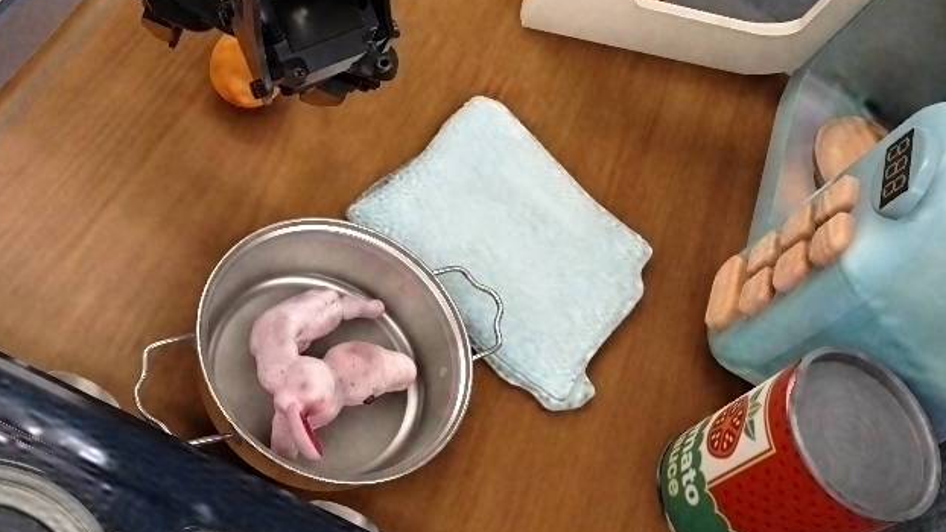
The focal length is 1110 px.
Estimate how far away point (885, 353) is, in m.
0.424
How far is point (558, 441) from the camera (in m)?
0.442
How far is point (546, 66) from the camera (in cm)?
55.3
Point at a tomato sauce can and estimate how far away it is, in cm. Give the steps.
Position in the image: (814, 418)
Edge pixels: (663, 515), (923, 410)
Apparent span = sqrt((923 - 663)^2 + (515 - 410)^2) = 280 px
True span: about 10.4 cm
Distance = focal length * true span / apparent span = 1110 * 10.4 / 280 = 41.2 cm
